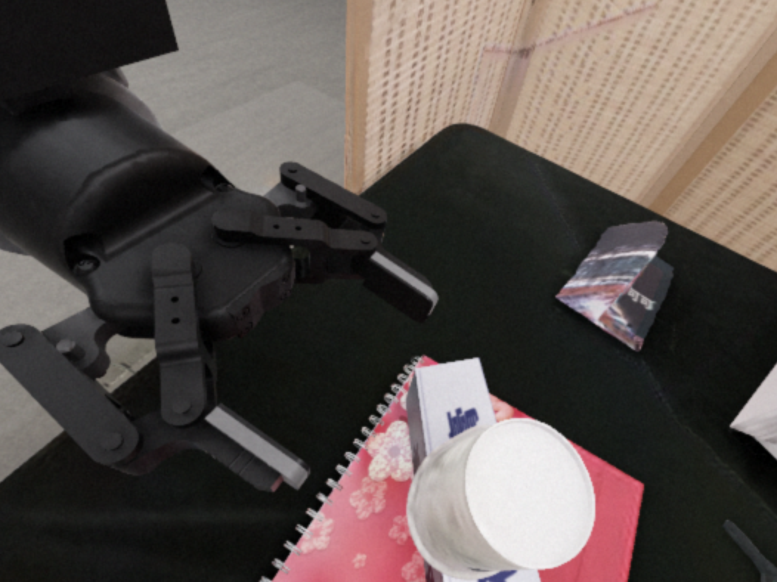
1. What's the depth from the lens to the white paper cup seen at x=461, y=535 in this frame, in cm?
~14.7 cm.
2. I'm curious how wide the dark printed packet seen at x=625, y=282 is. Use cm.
~9.7 cm.
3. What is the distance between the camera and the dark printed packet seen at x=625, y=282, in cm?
~32.9 cm.
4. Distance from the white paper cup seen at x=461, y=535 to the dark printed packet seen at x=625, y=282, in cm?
~27.0 cm.
